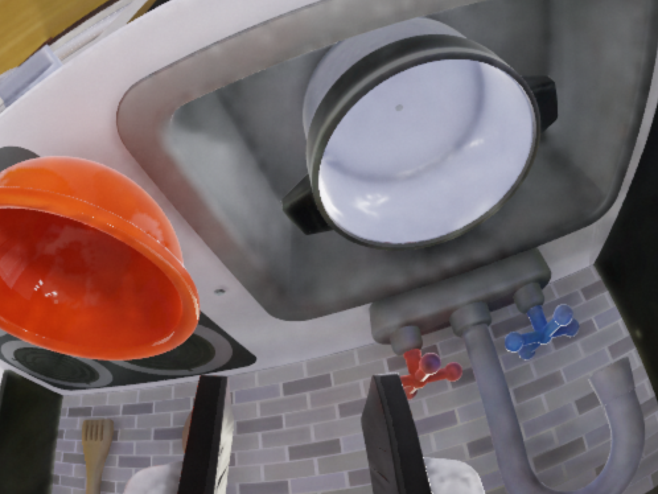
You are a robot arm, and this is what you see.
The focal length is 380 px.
The camera depth at the red cross-shaped knob at (430, 365) is 20.2 cm.
The orange bowl at (60, 283) is at a depth of 15.1 cm.
From the camera's viewpoint, the farther of the grey pot at (439, 147) and the spot at pixel (233, 266) is the grey pot at (439, 147).
The camera's distance to the faucet at (498, 412) comes out to 19.3 cm.
The distance from the camera to the blue cross-shaped tap handle at (545, 328) is 21.1 cm.
From the lens, the wooden utensil at (99, 440) is about 30.1 cm away.
Comparing the spot at pixel (152, 321) and the spot at pixel (399, 115), the smaller distance from the camera belongs to the spot at pixel (152, 321).
